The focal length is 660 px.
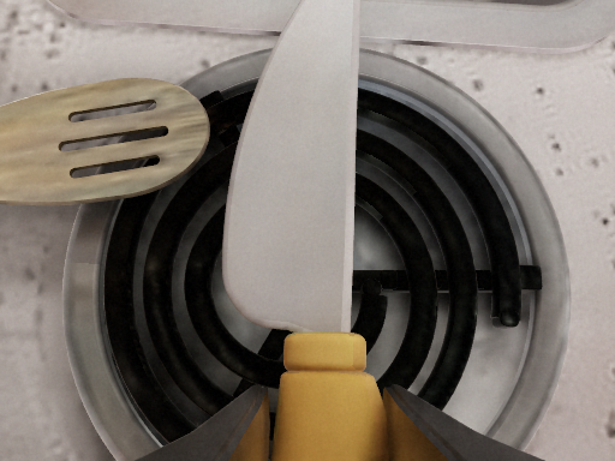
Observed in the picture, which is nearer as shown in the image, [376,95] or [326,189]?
[326,189]

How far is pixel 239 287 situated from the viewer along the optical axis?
0.409 ft

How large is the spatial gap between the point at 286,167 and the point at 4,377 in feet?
0.337

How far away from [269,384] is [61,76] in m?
0.108

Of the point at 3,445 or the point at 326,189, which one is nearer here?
the point at 326,189

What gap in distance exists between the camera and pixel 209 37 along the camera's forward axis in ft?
0.642

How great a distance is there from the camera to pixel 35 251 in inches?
7.17

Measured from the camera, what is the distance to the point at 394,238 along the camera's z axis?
0.548 feet

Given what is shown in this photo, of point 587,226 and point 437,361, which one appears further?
point 587,226

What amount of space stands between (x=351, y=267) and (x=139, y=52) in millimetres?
110

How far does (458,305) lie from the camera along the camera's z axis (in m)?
0.162

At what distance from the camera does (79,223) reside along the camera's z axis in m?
0.171

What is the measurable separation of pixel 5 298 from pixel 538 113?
15.8cm

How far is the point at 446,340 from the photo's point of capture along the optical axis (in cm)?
16.2

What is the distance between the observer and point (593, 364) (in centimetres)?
17.7

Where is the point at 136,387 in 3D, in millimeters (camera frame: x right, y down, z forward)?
(-40, 37, 157)

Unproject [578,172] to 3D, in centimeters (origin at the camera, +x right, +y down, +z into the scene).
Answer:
(7.7, -1.6, 18.8)
